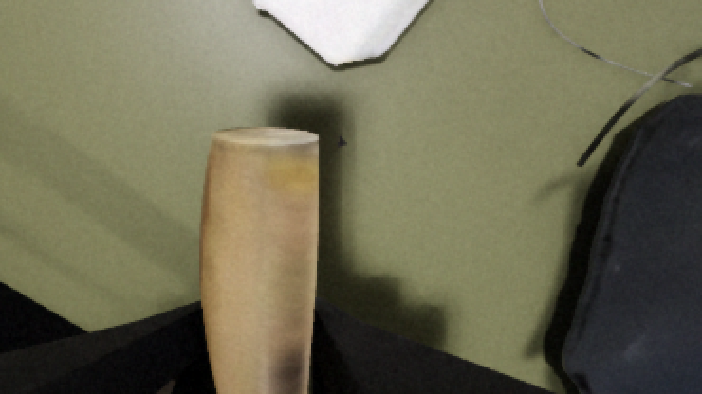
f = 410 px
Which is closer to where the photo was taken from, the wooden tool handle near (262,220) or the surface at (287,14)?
wooden tool handle near (262,220)
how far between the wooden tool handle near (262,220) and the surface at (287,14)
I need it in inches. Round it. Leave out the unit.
4
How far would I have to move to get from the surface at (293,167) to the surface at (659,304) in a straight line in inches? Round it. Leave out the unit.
7
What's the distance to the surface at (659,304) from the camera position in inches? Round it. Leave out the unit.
7
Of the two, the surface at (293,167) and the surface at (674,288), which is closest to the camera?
surface at (293,167)
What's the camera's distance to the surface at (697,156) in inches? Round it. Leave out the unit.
6
